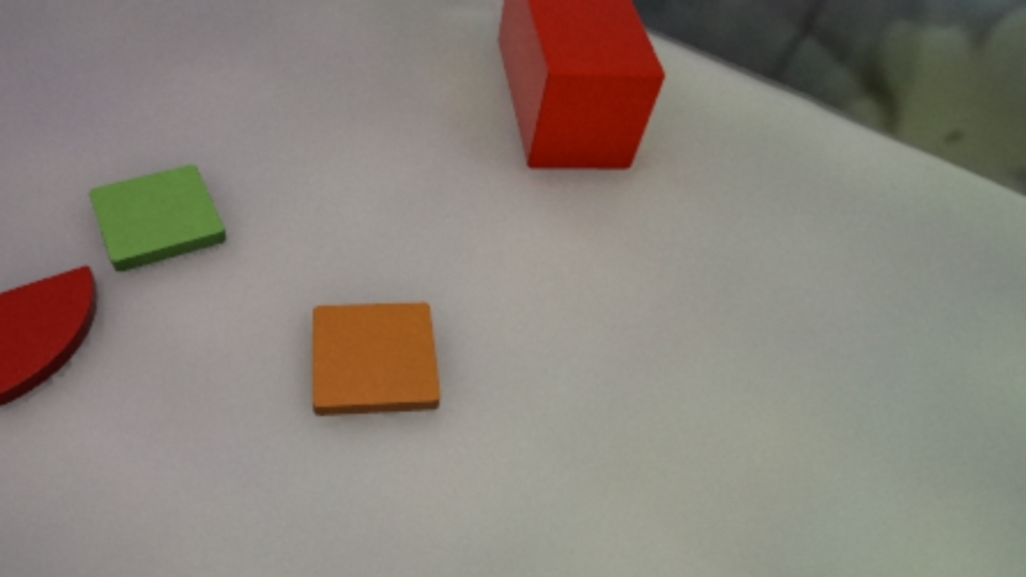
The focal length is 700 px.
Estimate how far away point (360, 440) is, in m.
0.14
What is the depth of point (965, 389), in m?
0.16
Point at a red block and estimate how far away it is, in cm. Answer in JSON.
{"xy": [590, 54], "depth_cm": 16.8}
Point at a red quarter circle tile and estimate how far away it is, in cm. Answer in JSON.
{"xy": [44, 329], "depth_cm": 13.9}
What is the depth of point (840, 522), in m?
0.13
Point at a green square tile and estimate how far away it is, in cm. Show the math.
Location: (136, 235)
Opposite edges: (101, 231), (211, 200)
Size in the image = sqrt((211 - 101)^2 + (231 - 200)^2) = 114 px
True size: about 2.5 cm
Distance from the camera = focal length * true size / size in the image = 700 * 2.5 / 114 = 15.4 cm
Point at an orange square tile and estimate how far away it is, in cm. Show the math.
Location: (353, 378)
Opposite edges: (313, 361), (434, 355)
Size in the image = sqrt((434 - 313)^2 + (361 - 355)^2) = 121 px
True size: about 2.4 cm
Distance from the camera = focal length * true size / size in the image = 700 * 2.4 / 121 = 13.9 cm
